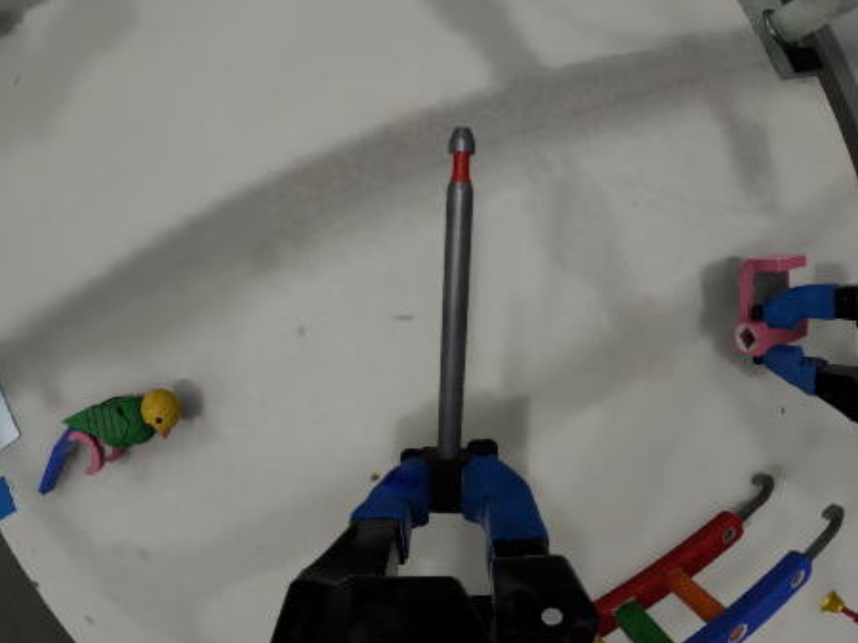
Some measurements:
Q1. Give the distance from the end effector fingertips to the toy bird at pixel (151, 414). (Unit: cm) A rough figure will do.
A1. 14 centimeters

Q2. Does the end effector need a leftward or rightward shift to align with the orange peg at pixel (689, 588)?
A2. right

Q3. How much left-right adjustment before the fingers are lined up with the red bar at pixel (702, 550)? (Unit: cm) A rough figure will do.
A3. 17 centimeters to the right

Q4. What forward advance puts the fingertips level with the red bar at pixel (702, 550)? (Unit: cm) A rough figure will do.
A4. 5 centimeters

Q5. How far is the red bar at pixel (702, 550) from the tool's pointing line, up or down, in the wrist camera image? (Unit: cm) A rough figure will do.
A5. 13 centimeters down

Q6. In its own camera frame, must the tool tip rise or drop to point straight at the orange peg at pixel (689, 588)?
A6. down

